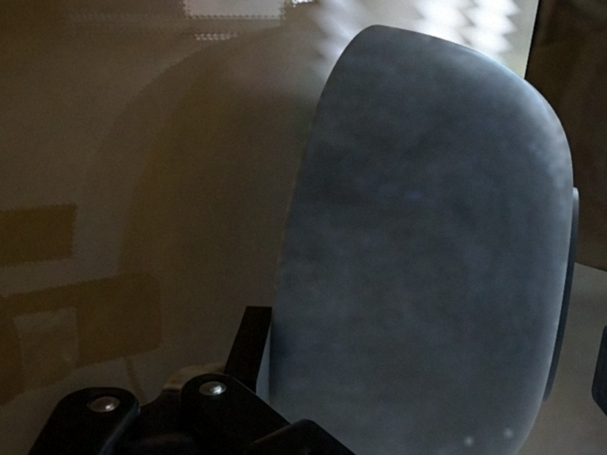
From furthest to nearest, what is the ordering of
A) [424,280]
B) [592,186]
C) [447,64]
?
1. [592,186]
2. [447,64]
3. [424,280]

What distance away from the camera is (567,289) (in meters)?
0.164

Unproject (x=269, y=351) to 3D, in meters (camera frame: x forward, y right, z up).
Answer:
(0.143, -0.008, -0.031)

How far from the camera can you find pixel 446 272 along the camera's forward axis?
0.137 m

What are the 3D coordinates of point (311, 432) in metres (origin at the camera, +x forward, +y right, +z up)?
(0.089, 0.001, -0.032)

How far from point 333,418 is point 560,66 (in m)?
0.497

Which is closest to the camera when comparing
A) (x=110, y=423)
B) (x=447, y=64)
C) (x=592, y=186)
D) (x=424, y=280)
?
(x=110, y=423)

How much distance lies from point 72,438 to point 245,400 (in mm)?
29

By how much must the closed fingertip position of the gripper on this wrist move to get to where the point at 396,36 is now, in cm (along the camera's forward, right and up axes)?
(1.0, -0.8, 8.9)

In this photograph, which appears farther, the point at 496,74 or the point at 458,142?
the point at 496,74

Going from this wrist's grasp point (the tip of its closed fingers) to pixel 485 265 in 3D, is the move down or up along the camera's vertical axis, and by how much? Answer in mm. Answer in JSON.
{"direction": "up", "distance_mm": 21}

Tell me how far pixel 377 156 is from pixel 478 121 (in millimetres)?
31

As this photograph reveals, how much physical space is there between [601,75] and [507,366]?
48.3cm

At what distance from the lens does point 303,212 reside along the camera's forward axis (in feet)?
0.461

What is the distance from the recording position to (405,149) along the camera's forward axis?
0.143m

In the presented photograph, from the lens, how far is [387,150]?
143mm

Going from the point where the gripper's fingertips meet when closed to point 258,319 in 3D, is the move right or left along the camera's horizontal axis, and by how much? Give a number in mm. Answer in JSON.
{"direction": "left", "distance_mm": 47}

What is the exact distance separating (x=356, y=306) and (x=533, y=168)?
0.061 meters

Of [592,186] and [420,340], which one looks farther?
[592,186]

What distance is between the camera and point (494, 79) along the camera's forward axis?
165mm

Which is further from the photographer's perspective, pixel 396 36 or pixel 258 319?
pixel 396 36

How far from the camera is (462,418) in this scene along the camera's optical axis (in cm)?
14.5

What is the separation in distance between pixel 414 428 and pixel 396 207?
0.186ft

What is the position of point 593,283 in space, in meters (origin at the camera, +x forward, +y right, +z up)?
(0.627, 0.322, -0.062)

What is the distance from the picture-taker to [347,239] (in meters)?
0.138

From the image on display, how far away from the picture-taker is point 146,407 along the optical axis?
0.363 ft

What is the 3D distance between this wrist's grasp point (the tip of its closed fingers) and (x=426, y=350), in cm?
2.9
